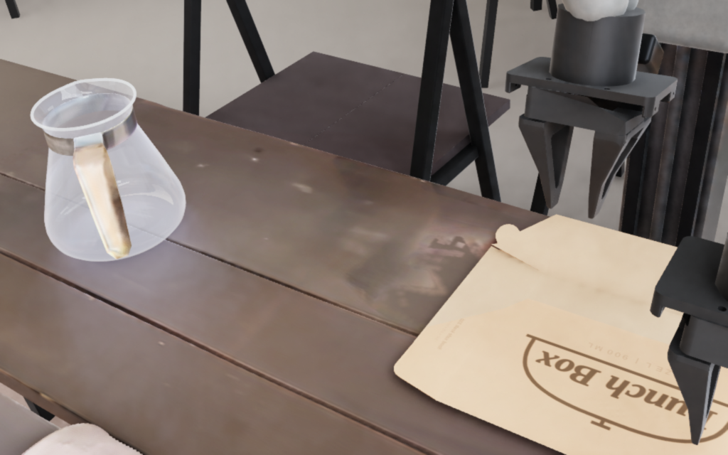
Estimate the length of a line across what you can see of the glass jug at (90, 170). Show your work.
True size ≈ 9.5 cm
Endpoints: (46, 176), (165, 161)
Apparent size = √((165 - 46)² + (176 - 161)²) = 120 px
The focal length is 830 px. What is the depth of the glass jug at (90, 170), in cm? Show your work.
Depth = focal length × true size / apparent size = 830 × 9.5 / 120 = 65.7 cm
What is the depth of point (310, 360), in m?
0.58
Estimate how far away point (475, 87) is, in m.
1.21
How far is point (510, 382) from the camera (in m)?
0.54
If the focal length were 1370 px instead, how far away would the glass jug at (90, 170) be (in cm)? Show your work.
Depth = focal length × true size / apparent size = 1370 × 9.5 / 120 = 108.5 cm
